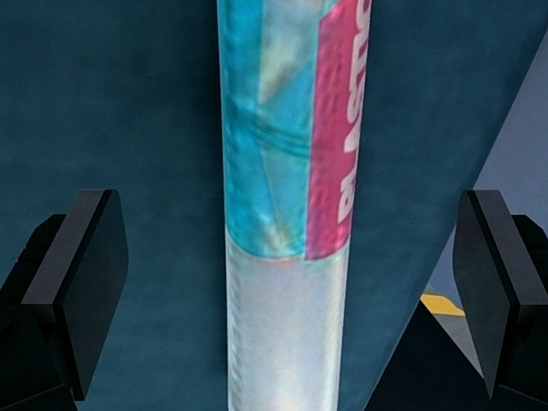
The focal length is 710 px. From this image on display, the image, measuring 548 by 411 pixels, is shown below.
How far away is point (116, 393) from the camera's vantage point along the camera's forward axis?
0.291 metres

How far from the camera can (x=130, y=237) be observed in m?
0.254

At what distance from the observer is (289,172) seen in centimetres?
20.8

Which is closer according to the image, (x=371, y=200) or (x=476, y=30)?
(x=476, y=30)

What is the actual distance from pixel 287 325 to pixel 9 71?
0.119m

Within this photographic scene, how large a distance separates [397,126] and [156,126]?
9.2cm

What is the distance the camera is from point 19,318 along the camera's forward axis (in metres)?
0.109

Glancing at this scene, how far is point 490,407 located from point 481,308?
44 millimetres

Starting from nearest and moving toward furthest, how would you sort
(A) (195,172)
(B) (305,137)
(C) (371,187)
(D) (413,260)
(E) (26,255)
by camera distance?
1. (E) (26,255)
2. (B) (305,137)
3. (A) (195,172)
4. (C) (371,187)
5. (D) (413,260)

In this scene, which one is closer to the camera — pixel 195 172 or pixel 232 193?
pixel 232 193

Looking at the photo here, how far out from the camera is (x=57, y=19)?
8.10 inches

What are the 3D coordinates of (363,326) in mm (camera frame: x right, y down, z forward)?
(41, 55, 321)

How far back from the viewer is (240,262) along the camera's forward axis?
235 mm

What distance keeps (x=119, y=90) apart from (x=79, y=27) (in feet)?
0.076

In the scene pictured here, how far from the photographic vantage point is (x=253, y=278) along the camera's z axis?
0.767 feet

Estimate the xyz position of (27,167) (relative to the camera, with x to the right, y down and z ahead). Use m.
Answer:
(-0.078, -0.012, 0.227)

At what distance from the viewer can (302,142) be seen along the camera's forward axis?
0.203 m

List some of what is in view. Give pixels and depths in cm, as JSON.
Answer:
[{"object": "plastic wrap roll", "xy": [305, 43], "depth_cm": 18.7}]
